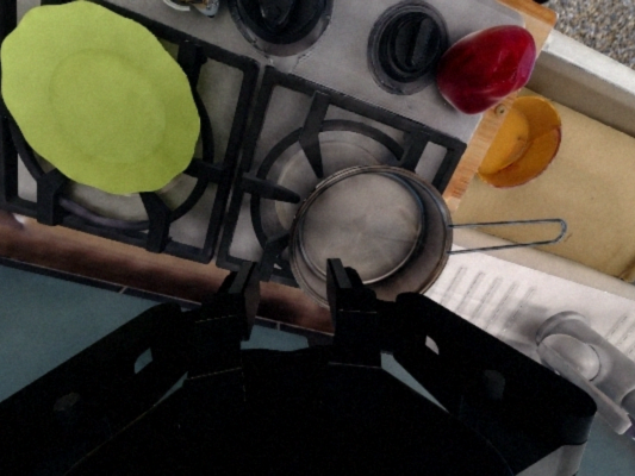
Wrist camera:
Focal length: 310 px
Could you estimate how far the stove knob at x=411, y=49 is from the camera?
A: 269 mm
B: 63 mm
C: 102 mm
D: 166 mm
D
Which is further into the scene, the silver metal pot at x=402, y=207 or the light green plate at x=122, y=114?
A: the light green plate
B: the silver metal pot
B
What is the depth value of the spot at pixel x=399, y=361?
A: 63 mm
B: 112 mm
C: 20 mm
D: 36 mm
B
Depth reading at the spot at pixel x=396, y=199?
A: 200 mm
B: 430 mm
A
